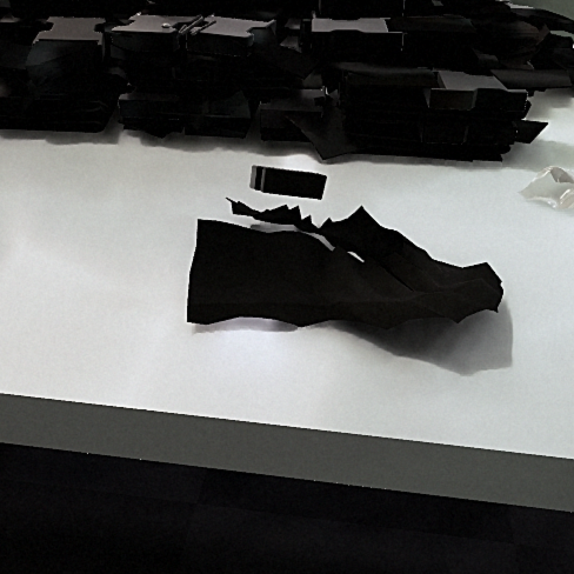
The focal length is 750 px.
Estimate the real-world distance between the surface at (x=399, y=460) and the surface at (x=369, y=340).
Options: 8.4 centimetres | 6.0 centimetres
6.0 centimetres
Estimate the camera's range to the surface at (x=40, y=199).
Options: 41.5 centimetres | 24.5 centimetres
41.5 centimetres
From the camera's viewpoint, is the surface at (x=98, y=168) closer in than the surface at (x=399, y=460)?
Options: Yes | No
No
How far away does the surface at (x=173, y=447) sit from the point where this was shot?
Options: 27.7 centimetres | 6.8 centimetres | 3.3 centimetres | 13.7 centimetres
27.7 centimetres
Find the distance between the surface at (x=32, y=475) and the camera.
Options: 124.6 centimetres | 260.0 centimetres | 59.7 centimetres
124.6 centimetres
How far away does the surface at (x=369, y=340) sit from the point where this was shot?
Options: 21.6 centimetres | 31.0 centimetres
31.0 centimetres
Under 60 centimetres from the camera, the surface at (x=221, y=452)?
Options: No | Yes
Yes
